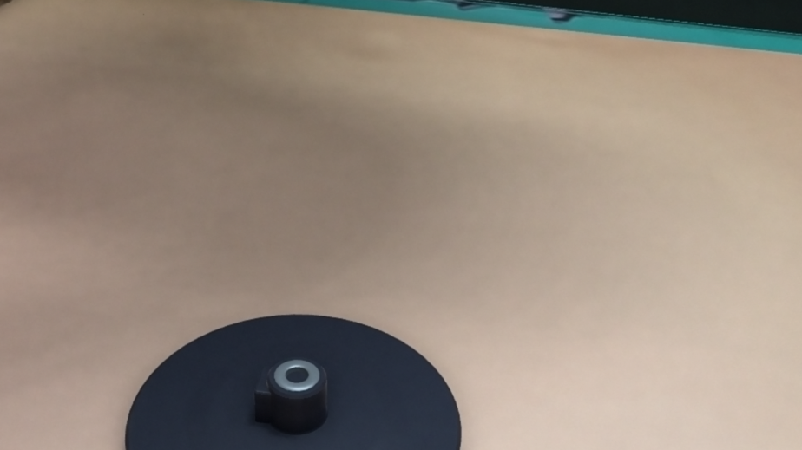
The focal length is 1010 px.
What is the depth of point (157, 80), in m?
0.31
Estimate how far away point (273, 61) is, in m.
0.32
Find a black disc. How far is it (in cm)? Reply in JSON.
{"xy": [312, 423], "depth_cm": 19.0}
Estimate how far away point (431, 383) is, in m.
0.21
